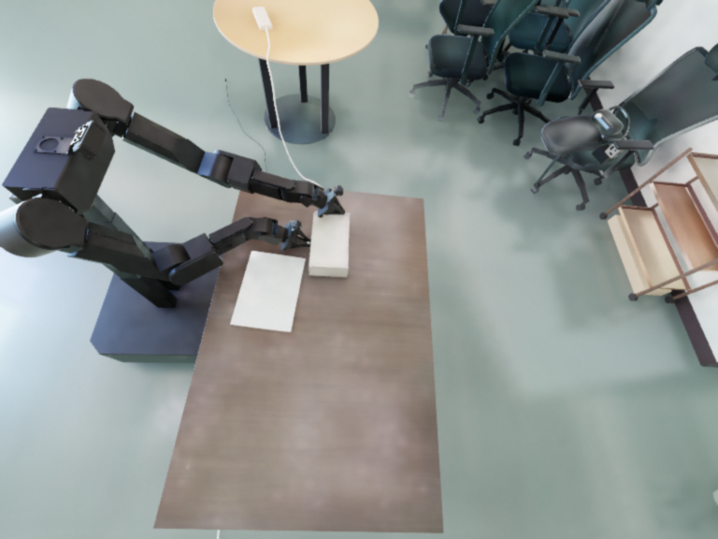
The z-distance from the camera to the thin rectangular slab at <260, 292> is 1.19 meters.
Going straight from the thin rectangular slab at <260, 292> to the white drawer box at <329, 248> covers 0.30 meters.
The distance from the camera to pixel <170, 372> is 1.72 meters.
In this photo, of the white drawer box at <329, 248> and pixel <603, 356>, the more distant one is pixel <603, 356>.
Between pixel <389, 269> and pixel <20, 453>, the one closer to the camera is pixel <389, 269>.
